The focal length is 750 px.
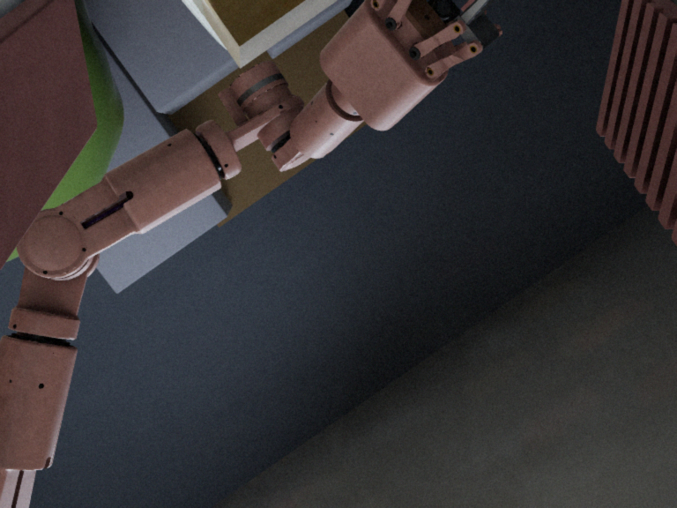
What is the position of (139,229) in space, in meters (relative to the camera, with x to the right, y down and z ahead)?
(-0.191, -0.023, 0.717)

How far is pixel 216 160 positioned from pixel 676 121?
2.231ft

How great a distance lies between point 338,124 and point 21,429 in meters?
0.414

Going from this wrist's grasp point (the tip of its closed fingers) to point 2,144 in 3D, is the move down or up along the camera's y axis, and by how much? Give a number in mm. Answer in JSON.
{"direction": "down", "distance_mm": 19}

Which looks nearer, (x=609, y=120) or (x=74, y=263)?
(x=609, y=120)

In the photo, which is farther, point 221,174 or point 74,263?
point 221,174

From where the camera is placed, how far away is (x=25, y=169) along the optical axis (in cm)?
8.0

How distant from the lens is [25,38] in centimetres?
8.0

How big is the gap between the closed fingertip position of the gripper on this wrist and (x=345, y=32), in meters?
0.514

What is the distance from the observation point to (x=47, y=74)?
8.6 cm

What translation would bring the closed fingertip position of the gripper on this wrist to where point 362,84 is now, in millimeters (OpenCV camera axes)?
(19, -110, 509)

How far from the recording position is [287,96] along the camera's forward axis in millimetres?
750

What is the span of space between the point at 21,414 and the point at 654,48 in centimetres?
73.1

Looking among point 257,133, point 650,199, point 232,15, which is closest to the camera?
point 650,199

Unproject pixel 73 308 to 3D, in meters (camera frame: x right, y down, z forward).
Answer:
(-0.268, 0.055, 0.755)

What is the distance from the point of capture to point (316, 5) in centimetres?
160.3

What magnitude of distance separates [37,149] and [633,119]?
0.070m

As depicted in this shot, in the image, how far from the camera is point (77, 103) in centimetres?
9.6

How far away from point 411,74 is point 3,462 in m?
0.515

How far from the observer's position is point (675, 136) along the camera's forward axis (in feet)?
0.261

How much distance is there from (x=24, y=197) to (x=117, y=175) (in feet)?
2.136

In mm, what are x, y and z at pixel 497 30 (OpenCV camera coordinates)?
(114, -161, 537)

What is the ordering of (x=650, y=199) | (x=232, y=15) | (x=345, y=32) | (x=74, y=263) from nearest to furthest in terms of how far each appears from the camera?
(x=650, y=199) → (x=345, y=32) → (x=74, y=263) → (x=232, y=15)

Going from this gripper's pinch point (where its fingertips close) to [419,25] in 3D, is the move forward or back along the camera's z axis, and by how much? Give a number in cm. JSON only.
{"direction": "forward", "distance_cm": 44.7}

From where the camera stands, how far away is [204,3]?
5.002 feet

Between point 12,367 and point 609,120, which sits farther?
point 12,367

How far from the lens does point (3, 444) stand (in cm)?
70.4
